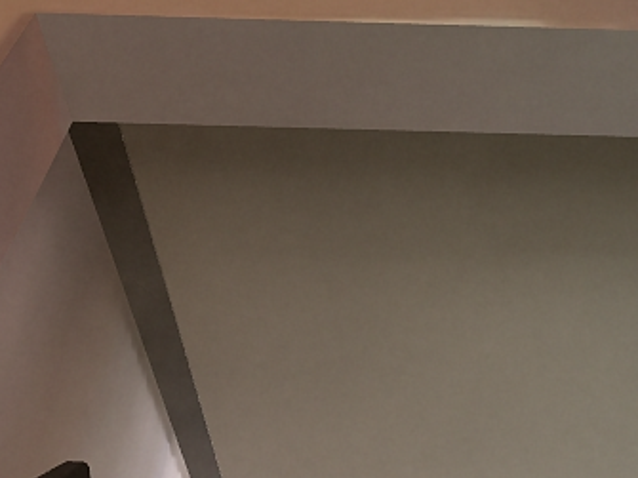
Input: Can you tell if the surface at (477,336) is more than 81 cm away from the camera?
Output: no
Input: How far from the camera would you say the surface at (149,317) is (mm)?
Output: 423 mm
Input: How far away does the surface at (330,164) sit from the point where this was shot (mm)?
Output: 306 mm
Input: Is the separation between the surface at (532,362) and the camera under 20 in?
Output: yes
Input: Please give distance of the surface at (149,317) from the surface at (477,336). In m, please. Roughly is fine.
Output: 0.17 m
